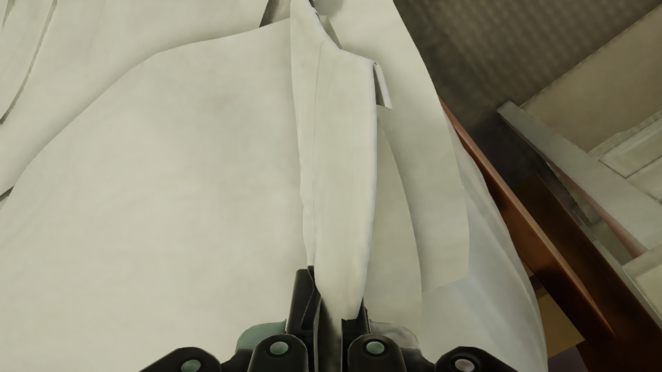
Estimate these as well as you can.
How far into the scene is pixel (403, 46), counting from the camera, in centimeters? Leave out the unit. 18.4
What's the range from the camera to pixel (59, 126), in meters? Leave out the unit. 0.224
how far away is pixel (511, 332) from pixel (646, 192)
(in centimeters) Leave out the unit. 16.6
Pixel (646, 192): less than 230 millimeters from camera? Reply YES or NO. NO
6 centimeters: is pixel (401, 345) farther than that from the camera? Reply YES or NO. YES
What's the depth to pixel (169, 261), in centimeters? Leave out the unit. 19.7
